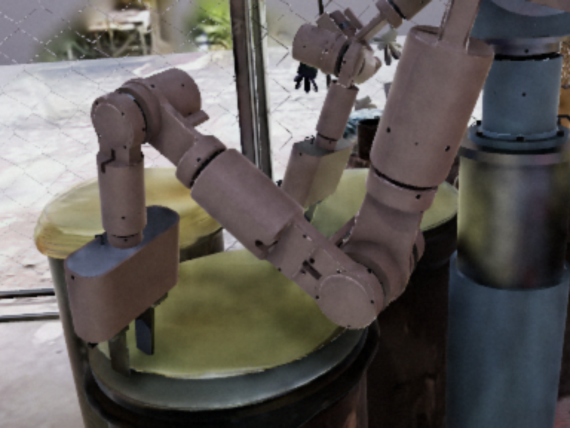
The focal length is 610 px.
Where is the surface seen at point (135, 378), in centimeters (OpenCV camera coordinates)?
(-18.8, 20.7, 77.2)

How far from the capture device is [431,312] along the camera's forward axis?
1.206 metres

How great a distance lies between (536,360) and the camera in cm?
90.6

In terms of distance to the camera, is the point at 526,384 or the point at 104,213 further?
the point at 526,384

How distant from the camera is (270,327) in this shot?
0.828 metres

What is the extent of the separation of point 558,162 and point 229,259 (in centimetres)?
54.9

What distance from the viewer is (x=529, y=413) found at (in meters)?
0.940

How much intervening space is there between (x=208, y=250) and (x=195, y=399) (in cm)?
54.9

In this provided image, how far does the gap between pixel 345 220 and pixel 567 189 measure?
43.1 cm

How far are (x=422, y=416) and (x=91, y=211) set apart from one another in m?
0.802

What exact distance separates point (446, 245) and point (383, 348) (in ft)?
0.789

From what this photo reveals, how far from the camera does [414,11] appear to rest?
1158 mm

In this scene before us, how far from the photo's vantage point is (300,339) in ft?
2.626

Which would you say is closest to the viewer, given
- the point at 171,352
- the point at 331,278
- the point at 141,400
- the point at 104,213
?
the point at 331,278

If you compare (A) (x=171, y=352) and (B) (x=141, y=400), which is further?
(A) (x=171, y=352)

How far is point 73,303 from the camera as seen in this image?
645mm

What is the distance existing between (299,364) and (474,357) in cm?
32.5

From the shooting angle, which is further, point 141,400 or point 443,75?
point 141,400

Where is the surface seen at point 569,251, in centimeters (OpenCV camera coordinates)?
(59.4, 7.9, 127.1)

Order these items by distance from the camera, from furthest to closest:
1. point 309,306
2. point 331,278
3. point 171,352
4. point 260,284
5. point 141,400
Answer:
point 260,284 > point 309,306 > point 171,352 > point 141,400 > point 331,278

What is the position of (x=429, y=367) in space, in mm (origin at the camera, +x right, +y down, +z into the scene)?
(297, 315, 1251)

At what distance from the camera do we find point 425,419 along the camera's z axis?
1.291 meters

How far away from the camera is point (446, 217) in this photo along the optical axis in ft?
3.796
